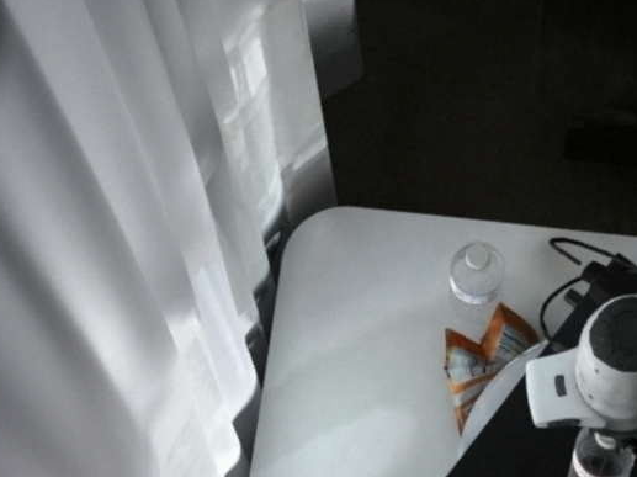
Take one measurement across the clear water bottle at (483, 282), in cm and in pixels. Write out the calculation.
Actual size ≈ 6.2 cm
Endpoints: (450, 281), (503, 283)
Apparent size = √((503 − 450)² + (283 − 281)²) = 53 px
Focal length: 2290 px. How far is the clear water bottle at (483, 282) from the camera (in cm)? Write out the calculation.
Distance = focal length × actual size ÷ apparent size = 2290 × 6.2 ÷ 53 = 267.9 cm
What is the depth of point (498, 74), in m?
3.659
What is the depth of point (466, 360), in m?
2.698
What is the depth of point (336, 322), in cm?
276.7
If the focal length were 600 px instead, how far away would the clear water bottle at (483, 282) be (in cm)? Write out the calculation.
Distance = focal length × actual size ÷ apparent size = 600 × 6.2 ÷ 53 = 70.2 cm
